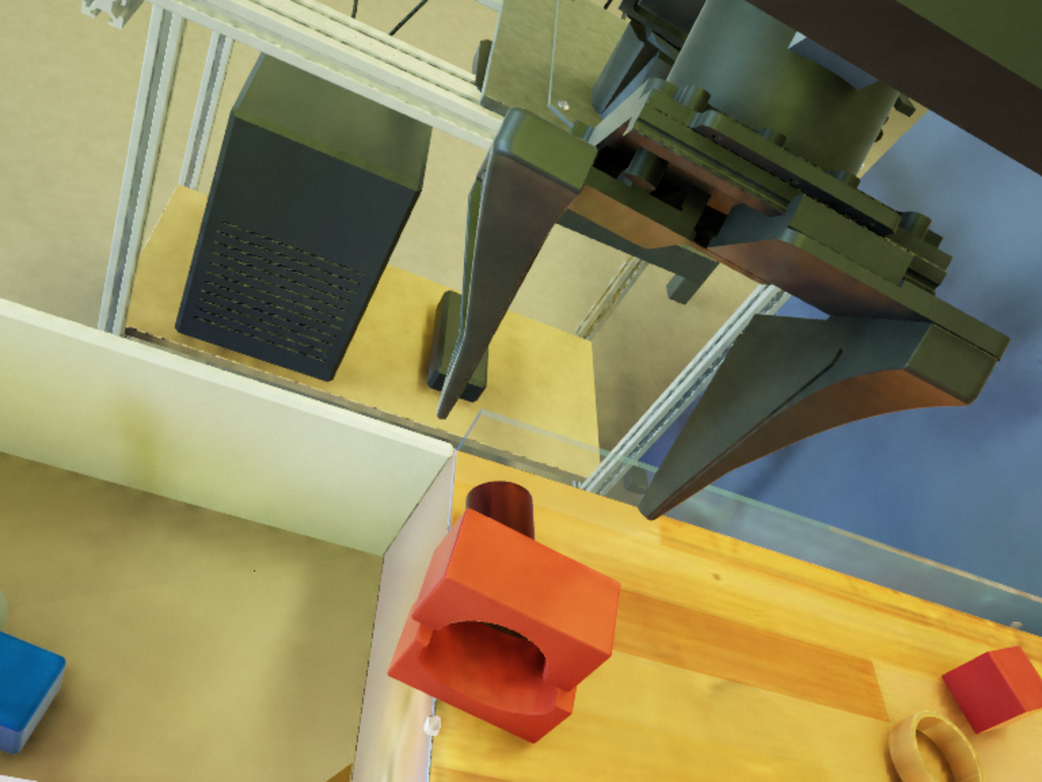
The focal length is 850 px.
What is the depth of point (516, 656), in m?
0.309
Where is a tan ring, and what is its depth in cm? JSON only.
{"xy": [957, 740], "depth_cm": 38.5}
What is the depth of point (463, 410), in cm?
93.1
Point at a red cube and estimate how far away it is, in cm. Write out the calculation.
Pixel: (999, 702)
Edge pixels: (960, 708), (1036, 670)
Apparent size = sqrt((1036 - 960)^2 + (708 - 670)^2) = 85 px
Actual size: about 4.0 cm
Depth = focal length * actual size / apparent size = 850 * 4.0 / 85 = 40.0 cm
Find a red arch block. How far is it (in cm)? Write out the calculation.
Pixel: (544, 604)
Edge pixels: (431, 559), (613, 644)
Apparent size = sqrt((613 - 431)^2 + (644 - 559)^2) = 201 px
Actual size: about 6.5 cm
Depth = focal length * actual size / apparent size = 850 * 6.5 / 201 = 27.5 cm
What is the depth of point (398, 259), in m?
1.333
